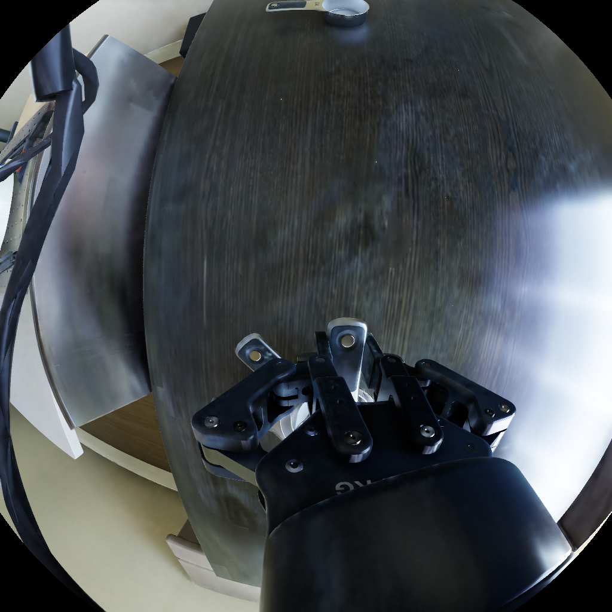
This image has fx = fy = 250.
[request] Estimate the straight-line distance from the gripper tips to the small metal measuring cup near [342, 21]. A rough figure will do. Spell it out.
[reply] Fifteen inches.
